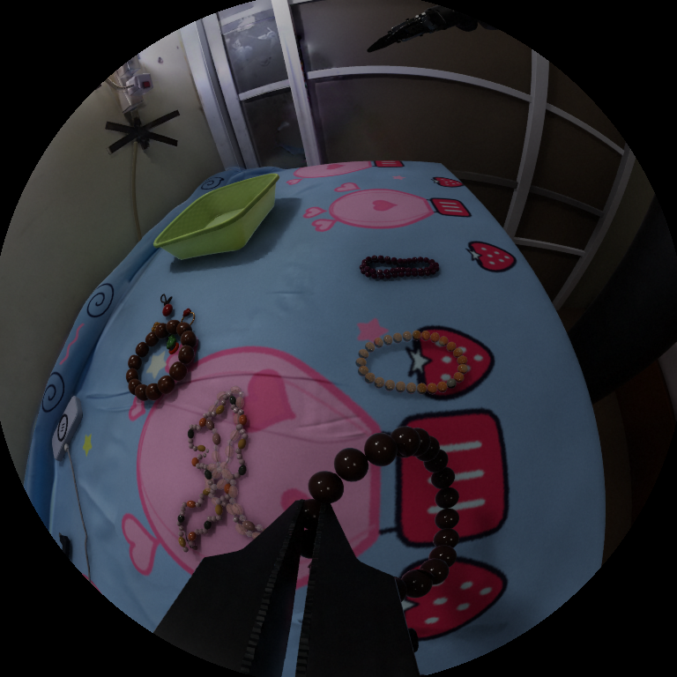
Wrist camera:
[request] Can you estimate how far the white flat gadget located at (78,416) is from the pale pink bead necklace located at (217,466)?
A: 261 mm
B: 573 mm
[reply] A
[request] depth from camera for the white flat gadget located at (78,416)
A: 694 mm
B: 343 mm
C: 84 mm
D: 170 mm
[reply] D
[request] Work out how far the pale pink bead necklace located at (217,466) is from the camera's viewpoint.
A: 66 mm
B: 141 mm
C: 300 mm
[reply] B
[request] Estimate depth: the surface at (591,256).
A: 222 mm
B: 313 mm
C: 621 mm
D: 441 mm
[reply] C
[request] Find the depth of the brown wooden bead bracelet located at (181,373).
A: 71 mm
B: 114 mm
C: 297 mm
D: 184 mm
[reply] D
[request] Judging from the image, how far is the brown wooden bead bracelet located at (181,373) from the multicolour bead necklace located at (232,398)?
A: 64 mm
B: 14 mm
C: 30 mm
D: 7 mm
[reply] A
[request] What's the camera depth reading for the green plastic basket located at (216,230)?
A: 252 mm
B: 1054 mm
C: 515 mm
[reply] A
